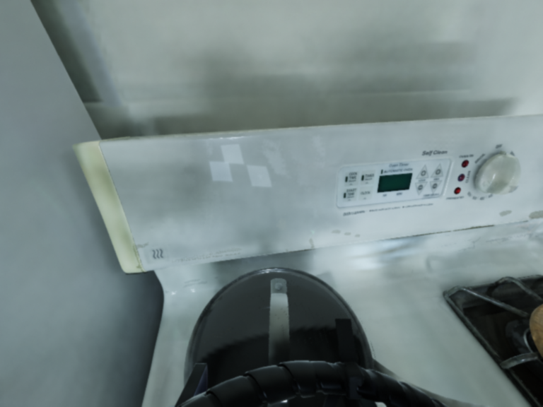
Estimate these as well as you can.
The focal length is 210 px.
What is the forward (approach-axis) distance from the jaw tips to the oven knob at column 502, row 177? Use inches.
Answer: 4.6in
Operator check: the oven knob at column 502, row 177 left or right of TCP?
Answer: right
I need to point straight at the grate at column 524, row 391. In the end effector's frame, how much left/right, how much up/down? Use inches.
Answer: right by 12.3in, down by 5.0in
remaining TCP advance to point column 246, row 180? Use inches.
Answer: 3.4in
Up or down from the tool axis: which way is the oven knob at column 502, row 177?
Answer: up
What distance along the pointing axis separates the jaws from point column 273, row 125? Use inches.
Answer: 10.9in
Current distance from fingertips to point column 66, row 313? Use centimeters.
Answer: 20.3cm
